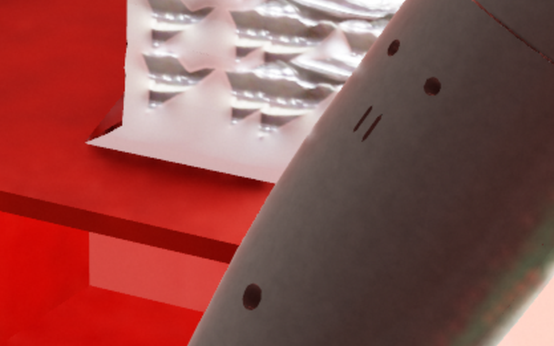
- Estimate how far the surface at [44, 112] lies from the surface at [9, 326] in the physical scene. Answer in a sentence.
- My estimate is 0.33 metres.
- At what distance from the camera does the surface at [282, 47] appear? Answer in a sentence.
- The depth is 2.60 metres.
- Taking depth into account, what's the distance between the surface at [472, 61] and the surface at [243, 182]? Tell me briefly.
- Approximately 0.53 metres.
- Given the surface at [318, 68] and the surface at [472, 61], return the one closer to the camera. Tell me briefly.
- The surface at [472, 61], it seems.
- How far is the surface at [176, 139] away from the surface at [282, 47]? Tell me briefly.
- Roughly 0.08 metres in a straight line.
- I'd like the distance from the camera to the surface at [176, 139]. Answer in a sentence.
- It's roughly 2.64 metres from the lens.
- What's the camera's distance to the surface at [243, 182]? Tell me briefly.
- Roughly 2.65 metres.
